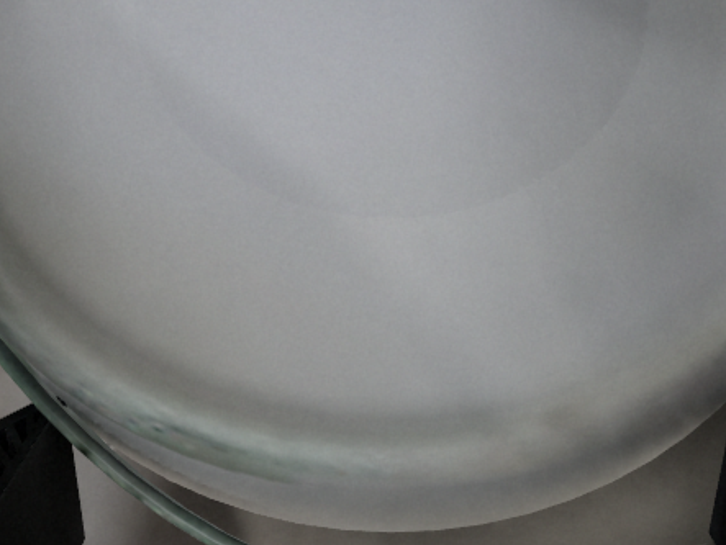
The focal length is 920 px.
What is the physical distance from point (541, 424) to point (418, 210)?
0.119 feet

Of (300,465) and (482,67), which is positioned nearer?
(300,465)

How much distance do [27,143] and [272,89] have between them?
1.52 inches

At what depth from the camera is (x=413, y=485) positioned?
121 mm

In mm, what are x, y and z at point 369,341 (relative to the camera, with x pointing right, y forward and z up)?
(1, 129, -10)

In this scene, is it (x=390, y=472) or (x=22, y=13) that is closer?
(x=390, y=472)

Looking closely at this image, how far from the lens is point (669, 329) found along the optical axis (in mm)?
128

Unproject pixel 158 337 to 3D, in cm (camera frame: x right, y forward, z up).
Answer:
(-2.9, 13.0, -0.9)

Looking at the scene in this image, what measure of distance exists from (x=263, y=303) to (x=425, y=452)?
0.103ft

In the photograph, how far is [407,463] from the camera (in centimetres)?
12.0

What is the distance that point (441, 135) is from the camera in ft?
0.462

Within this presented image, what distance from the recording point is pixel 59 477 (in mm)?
137

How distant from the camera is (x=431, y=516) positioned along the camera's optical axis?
13.5cm

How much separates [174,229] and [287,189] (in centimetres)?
1.8

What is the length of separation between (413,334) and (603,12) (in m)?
0.063

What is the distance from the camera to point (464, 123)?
141mm

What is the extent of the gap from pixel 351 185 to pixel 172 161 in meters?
0.028

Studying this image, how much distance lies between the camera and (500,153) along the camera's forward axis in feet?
0.457

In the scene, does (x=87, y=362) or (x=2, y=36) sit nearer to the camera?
(x=87, y=362)

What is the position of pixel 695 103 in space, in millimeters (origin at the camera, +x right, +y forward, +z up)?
(52, 142, 26)

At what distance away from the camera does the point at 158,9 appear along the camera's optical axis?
150mm
